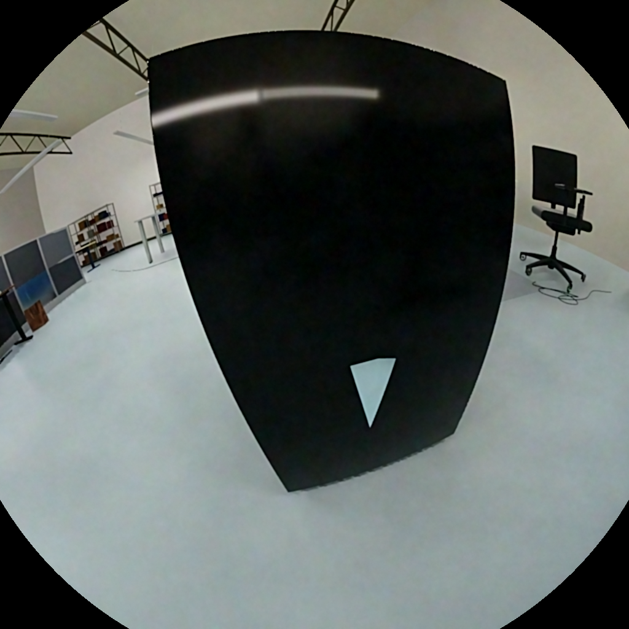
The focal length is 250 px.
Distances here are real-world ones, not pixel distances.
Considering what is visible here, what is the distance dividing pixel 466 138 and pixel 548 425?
85.5 cm

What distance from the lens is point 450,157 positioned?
0.749 ft

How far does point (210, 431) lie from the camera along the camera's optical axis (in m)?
0.725

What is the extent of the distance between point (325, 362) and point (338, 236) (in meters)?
0.161

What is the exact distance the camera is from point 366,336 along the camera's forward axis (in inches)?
12.56

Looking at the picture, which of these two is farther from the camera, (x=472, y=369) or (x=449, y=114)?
(x=472, y=369)

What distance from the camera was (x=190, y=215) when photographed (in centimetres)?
20.4

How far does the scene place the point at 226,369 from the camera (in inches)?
11.54

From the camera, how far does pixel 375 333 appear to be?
0.320m

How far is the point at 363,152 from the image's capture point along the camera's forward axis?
0.695ft

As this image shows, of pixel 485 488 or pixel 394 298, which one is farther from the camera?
pixel 485 488

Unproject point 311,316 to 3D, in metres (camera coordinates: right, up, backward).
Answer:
(-0.003, -0.002, -0.286)

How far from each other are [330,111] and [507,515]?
0.838 metres

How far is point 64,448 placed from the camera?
581 millimetres

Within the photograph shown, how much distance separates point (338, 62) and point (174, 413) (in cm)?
104.7

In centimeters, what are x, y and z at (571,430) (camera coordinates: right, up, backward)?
(83.8, -37.8, -44.5)

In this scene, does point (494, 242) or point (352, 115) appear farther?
point (494, 242)

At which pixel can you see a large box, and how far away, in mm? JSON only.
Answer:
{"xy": [357, 196], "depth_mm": 233}
